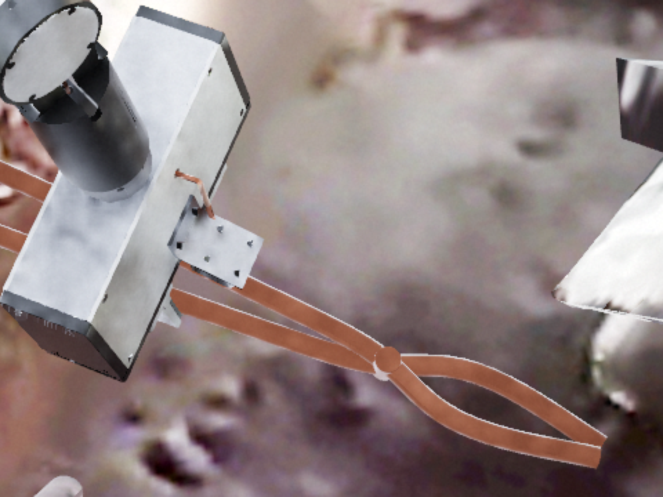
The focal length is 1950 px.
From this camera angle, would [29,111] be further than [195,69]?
No

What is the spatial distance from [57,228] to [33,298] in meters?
0.03

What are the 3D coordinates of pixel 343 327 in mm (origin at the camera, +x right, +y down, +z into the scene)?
(6, 41, 1017)

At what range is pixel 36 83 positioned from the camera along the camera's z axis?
2.462 ft

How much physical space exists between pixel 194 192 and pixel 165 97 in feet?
0.20

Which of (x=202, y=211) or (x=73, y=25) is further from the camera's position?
(x=202, y=211)

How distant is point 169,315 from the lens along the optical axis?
3.288ft

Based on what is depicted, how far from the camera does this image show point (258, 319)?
102.2 cm

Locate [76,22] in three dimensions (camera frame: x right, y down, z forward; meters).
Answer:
(-0.097, -0.086, 0.740)

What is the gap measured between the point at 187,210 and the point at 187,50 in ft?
0.26

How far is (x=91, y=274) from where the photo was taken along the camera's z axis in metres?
0.85

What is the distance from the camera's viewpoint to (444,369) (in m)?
1.02

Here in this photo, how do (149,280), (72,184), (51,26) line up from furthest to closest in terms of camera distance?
(149,280)
(72,184)
(51,26)

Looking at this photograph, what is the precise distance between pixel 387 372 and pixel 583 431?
4.21 inches

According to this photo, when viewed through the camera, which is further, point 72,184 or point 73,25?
point 72,184

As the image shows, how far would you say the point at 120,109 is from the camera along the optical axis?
2.609 feet

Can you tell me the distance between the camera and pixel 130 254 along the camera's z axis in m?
0.86

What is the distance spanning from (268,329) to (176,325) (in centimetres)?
4.8

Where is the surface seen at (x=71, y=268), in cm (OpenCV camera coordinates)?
(-11.4, 0.9, 85.5)

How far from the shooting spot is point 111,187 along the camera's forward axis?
0.84 m

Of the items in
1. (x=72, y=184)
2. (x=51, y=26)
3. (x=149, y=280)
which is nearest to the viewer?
(x=51, y=26)

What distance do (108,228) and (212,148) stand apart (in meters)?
0.09

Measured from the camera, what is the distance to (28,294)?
853mm
